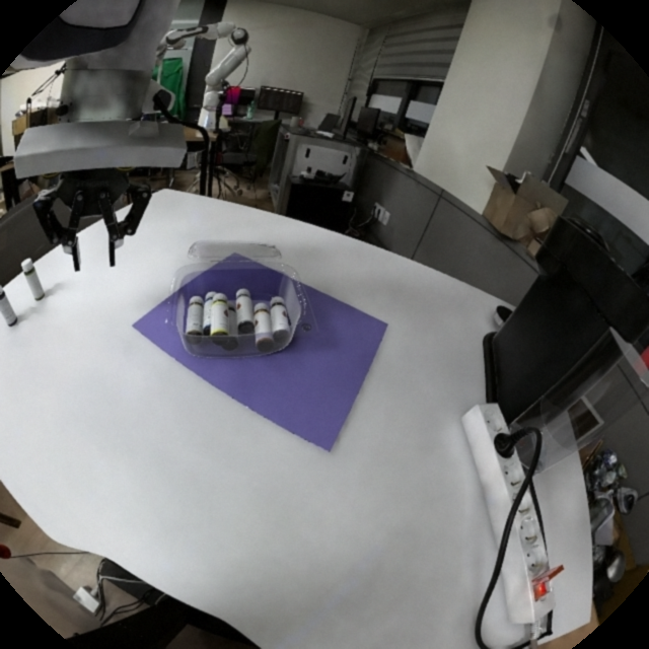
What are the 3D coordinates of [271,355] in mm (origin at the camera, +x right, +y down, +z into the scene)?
(-72, 42, 374)

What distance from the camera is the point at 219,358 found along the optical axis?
34.9cm

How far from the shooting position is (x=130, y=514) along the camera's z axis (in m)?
0.184

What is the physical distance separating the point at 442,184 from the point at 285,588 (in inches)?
77.83

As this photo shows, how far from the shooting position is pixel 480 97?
1107 mm

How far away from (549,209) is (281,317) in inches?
52.69

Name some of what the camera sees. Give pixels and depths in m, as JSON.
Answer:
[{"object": "open carton", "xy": [523, 219], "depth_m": 1.050}, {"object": "white bottle", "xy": [223, 319], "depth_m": 0.338}, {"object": "clear container", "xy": [567, 408], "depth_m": 0.234}, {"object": "purple mat", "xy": [322, 379], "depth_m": 0.366}]

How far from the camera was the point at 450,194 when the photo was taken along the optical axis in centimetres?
151.1

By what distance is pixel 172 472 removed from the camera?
0.763 feet

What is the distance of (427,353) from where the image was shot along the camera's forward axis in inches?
17.94

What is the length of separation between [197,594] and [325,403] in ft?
0.872

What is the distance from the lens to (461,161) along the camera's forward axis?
1.375 metres

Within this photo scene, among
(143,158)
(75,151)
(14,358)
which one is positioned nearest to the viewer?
(75,151)

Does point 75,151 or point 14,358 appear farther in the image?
point 14,358

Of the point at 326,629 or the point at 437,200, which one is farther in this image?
the point at 437,200

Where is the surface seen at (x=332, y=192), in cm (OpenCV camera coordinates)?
(5.5, -95.2, 187.0)

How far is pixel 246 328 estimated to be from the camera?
0.377 meters

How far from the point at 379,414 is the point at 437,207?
1699mm
